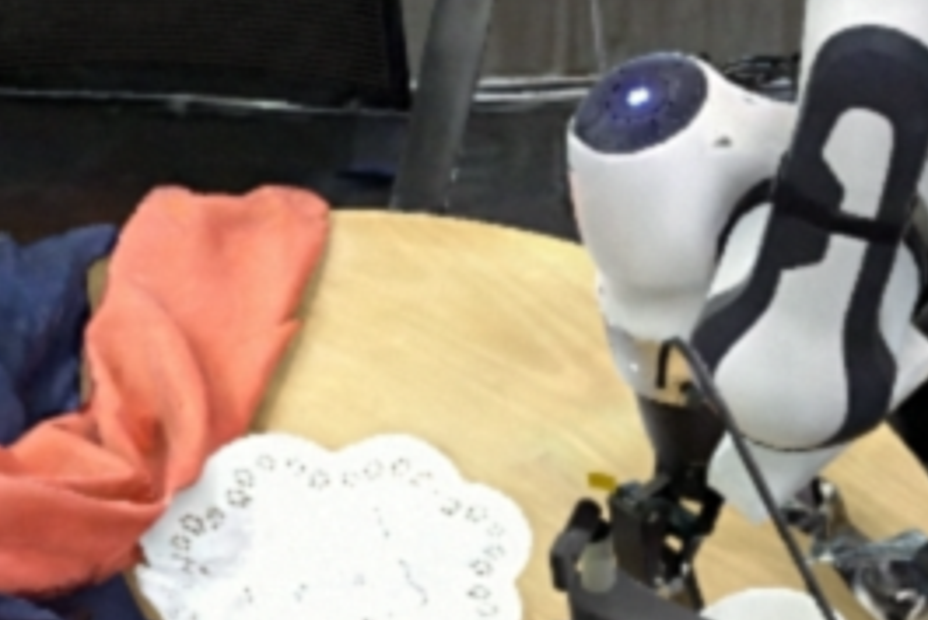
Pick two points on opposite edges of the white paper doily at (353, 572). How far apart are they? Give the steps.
Real size ≈ 21.7 cm
Opposite edges: (137, 572), (517, 572)
Apparent size = 517 - 137 = 380 px
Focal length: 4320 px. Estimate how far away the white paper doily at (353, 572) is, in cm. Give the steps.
Depth = focal length · real size / apparent size = 4320 · 21.7 / 380 = 246.7 cm
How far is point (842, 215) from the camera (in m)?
1.950
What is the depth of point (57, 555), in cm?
246.2
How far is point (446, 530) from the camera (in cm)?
251.8
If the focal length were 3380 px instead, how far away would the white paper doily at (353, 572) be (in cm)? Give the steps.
Depth = focal length · real size / apparent size = 3380 · 21.7 / 380 = 193.0 cm
